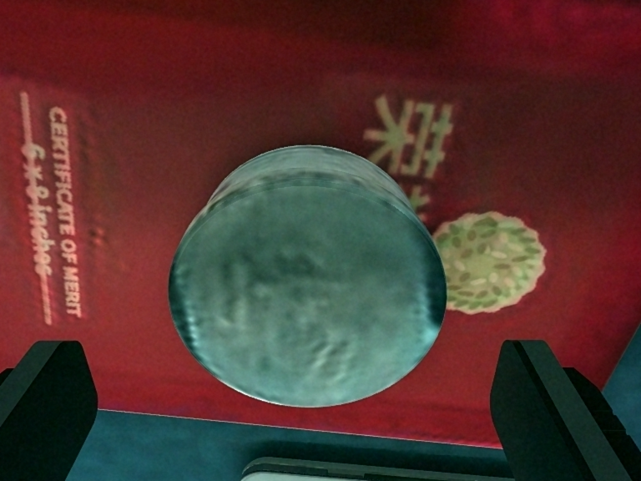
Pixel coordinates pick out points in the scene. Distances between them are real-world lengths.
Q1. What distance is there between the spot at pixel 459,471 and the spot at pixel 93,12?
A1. 21.3 centimeters

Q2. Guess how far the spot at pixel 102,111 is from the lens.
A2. 12.3 centimeters

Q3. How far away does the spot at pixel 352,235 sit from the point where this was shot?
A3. 10.7 centimeters

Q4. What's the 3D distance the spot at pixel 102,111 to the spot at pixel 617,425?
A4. 13.1 centimeters

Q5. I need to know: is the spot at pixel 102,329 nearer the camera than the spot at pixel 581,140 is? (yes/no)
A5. no

